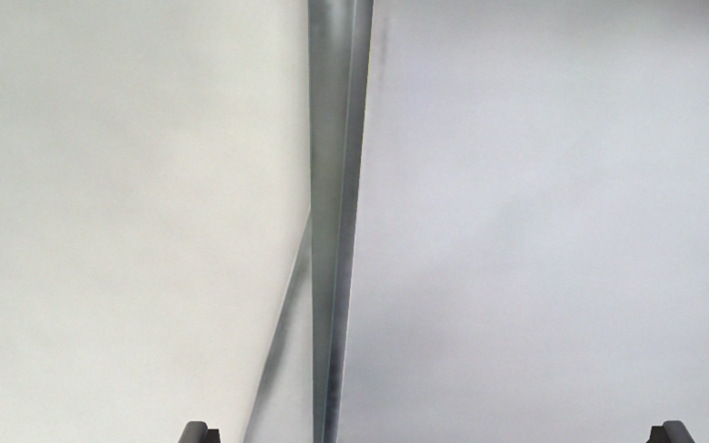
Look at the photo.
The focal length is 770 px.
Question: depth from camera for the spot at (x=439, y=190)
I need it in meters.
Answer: 0.184 meters.

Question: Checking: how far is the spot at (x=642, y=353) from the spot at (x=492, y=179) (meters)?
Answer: 0.067 meters.

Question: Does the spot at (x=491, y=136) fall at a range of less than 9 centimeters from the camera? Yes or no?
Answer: No.

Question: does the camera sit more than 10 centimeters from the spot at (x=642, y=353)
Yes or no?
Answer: Yes.

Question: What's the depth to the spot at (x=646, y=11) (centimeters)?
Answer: 16.3 centimeters.

